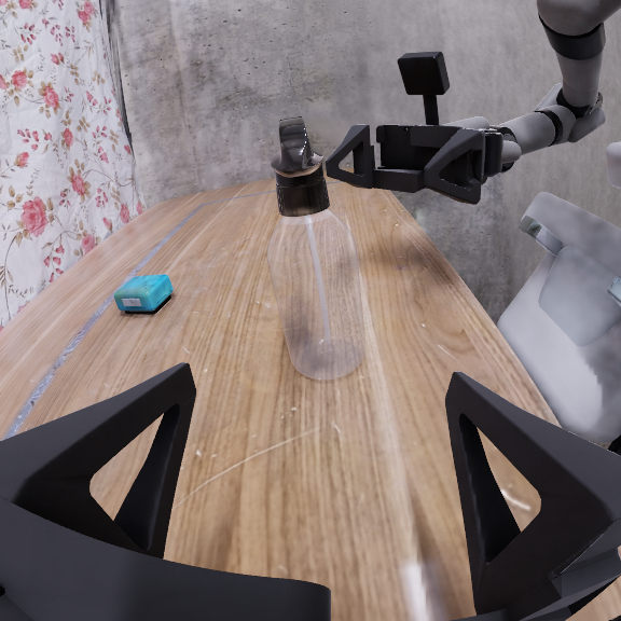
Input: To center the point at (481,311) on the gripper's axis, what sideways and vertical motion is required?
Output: Right by 0.141 m; down by 0.078 m.
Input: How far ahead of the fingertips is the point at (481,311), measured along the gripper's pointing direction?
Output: 0.182 m.
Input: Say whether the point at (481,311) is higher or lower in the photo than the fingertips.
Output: Higher.
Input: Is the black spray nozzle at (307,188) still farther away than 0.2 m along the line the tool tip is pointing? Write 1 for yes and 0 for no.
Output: 0
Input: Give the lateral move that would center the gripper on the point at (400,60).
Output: Right by 0.066 m.
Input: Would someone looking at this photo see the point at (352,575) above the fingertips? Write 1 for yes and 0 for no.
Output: 0.
